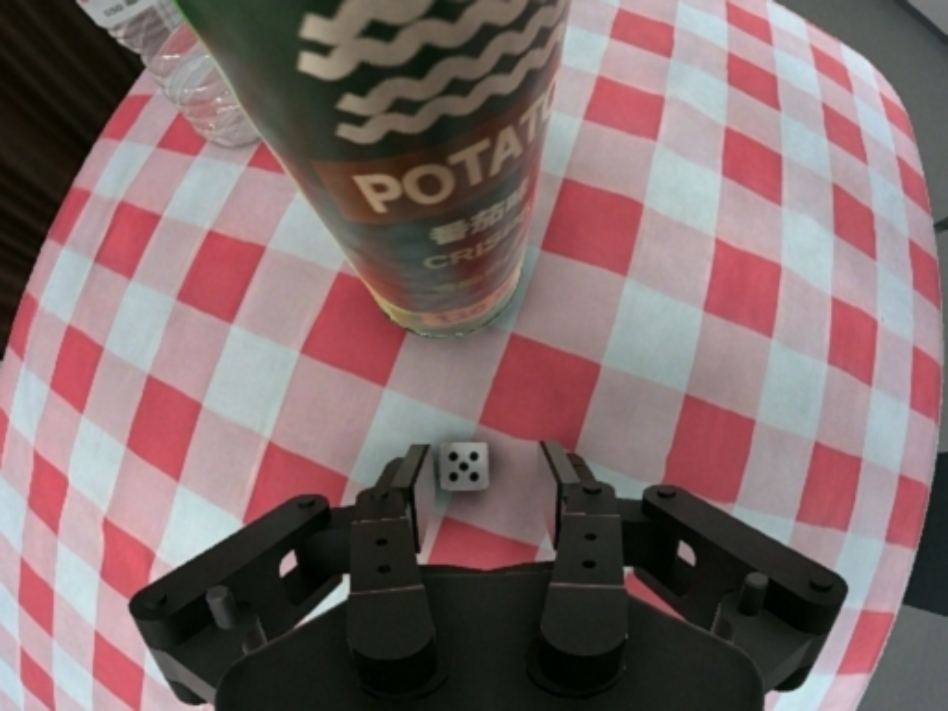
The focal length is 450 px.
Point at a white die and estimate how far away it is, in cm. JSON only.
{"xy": [473, 471], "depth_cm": 15.8}
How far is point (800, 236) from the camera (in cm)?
19.3
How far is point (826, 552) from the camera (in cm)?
16.1
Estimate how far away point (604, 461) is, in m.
0.17
